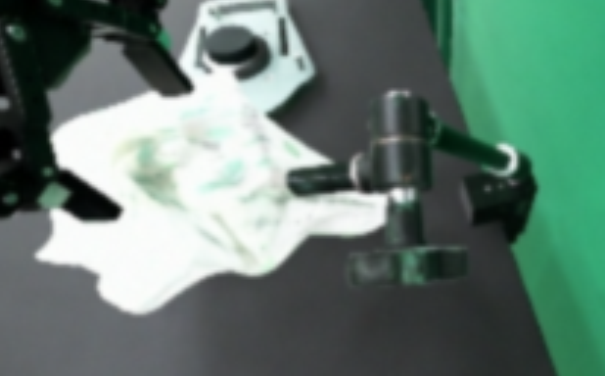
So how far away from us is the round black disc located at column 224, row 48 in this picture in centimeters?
62.7 centimetres
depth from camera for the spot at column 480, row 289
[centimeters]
41.2 centimetres
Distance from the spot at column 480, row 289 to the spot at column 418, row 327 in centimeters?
7.1 centimetres
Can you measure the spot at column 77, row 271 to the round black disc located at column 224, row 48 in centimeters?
29.5 centimetres
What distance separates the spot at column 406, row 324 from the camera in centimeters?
41.8 centimetres
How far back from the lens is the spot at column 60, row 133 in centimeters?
35.6 centimetres
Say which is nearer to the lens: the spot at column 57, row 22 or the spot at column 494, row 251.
the spot at column 57, row 22
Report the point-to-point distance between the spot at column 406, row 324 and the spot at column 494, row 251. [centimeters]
11.8 centimetres
